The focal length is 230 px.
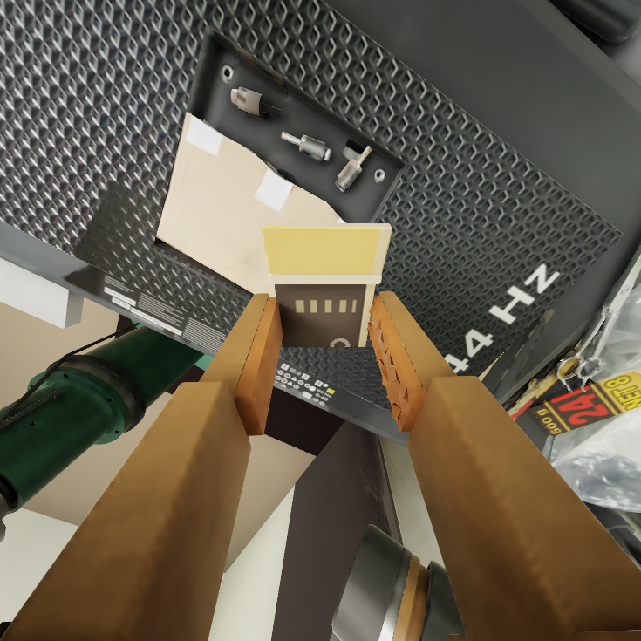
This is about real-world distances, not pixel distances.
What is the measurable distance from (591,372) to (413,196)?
247 millimetres

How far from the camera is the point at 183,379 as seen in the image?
1165mm

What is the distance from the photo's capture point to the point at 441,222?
137 mm

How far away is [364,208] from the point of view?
145mm

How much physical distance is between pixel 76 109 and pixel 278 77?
0.371ft

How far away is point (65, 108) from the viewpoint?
12.9cm

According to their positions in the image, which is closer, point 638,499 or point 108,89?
point 108,89

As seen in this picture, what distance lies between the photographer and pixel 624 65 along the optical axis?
0.475 feet

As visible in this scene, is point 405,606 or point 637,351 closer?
point 405,606

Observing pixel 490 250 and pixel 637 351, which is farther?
pixel 637 351

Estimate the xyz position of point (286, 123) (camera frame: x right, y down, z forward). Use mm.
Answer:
(-19, -112, 132)

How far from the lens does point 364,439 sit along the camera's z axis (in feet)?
3.082

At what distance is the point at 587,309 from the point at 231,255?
286 mm

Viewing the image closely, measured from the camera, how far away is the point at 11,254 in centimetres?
19.9

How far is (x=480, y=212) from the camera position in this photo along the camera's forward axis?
134 millimetres

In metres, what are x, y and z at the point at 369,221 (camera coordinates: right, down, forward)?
(0.032, -0.064, 0.147)

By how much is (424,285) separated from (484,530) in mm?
145

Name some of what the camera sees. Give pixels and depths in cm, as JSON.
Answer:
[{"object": "small metal cylinder", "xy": [309, 150], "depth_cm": 12.9}]
